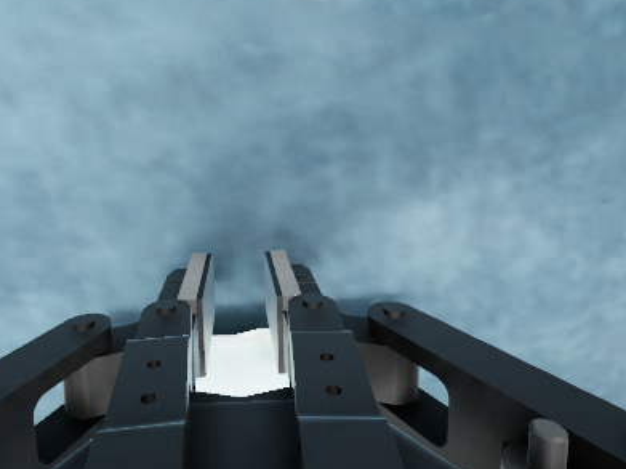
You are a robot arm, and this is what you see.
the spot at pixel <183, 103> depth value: 5 inches
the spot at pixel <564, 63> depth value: 6 inches
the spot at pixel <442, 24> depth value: 5 inches
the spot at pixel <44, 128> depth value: 5 inches
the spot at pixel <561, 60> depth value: 6 inches
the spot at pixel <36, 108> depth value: 5 inches
